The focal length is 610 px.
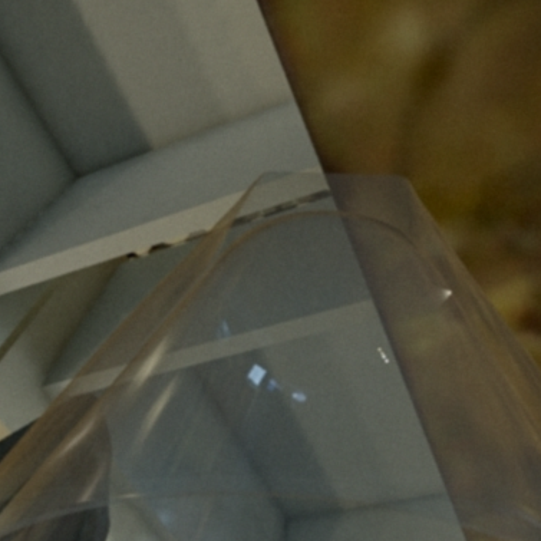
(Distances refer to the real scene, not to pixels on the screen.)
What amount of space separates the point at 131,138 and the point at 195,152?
2.91 inches

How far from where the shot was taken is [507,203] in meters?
0.210

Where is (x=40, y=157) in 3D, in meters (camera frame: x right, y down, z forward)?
(-0.155, -0.076, 0.425)

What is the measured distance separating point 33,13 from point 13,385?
23.2 centimetres

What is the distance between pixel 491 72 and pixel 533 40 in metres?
0.014

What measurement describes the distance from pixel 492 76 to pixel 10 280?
0.863ft

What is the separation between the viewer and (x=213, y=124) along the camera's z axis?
0.421 meters

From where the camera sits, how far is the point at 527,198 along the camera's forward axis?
20.8 centimetres

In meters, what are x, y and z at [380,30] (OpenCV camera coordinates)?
(0.034, -0.073, 0.187)

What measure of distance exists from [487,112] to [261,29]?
226 millimetres

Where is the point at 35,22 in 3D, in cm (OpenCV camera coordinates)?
(-14.9, -15.7, 40.2)

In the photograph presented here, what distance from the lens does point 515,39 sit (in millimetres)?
183

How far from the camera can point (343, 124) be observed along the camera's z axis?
0.204 metres

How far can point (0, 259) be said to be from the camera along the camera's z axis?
35.5 cm

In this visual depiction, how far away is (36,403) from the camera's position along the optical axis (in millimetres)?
372

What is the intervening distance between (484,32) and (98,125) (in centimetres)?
31.1

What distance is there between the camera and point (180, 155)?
0.394 meters

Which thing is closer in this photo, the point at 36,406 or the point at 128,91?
the point at 36,406

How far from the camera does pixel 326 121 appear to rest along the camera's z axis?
8.04 inches
